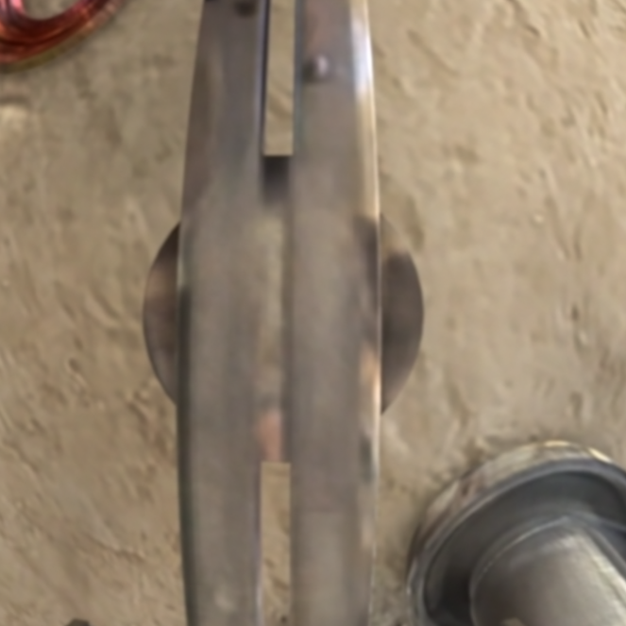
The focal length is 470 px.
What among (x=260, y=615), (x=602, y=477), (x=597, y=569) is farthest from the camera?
(x=602, y=477)

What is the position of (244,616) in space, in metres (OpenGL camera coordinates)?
(-0.025, -0.113, -0.148)

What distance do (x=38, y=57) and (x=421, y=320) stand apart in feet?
1.126

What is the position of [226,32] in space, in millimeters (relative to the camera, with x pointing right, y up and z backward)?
(-35, 119, -172)

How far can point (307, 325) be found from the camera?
158 millimetres

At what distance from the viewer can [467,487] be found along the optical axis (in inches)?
11.65

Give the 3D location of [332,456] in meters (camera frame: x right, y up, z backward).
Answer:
(0.007, -0.048, -0.154)

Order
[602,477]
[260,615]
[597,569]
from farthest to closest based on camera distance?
[602,477]
[597,569]
[260,615]

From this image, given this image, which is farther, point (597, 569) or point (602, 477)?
point (602, 477)

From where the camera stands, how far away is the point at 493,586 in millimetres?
259

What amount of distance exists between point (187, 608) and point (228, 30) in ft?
0.764

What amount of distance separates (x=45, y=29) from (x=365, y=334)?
34.4 centimetres

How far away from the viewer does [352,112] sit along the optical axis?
0.166 meters

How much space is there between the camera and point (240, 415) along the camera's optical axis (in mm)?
156

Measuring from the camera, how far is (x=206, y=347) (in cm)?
15.9

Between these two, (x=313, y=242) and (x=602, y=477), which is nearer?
(x=313, y=242)

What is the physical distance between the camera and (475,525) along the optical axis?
0.298 m

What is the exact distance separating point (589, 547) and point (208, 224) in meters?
0.294

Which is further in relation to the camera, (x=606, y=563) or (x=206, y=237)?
(x=606, y=563)

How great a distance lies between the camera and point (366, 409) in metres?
0.155

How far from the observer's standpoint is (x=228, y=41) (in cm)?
17.1

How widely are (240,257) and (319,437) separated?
0.068 m
